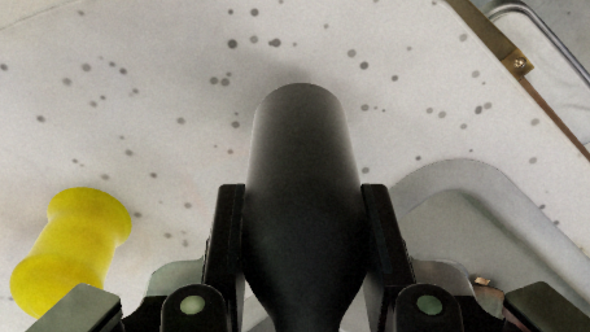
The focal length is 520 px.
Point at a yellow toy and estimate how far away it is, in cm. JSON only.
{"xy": [79, 230], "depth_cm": 19.6}
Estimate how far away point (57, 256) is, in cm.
18.1
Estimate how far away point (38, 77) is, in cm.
18.6
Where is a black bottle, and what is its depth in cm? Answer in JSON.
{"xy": [306, 275], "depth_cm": 10.7}
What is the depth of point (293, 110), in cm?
15.4
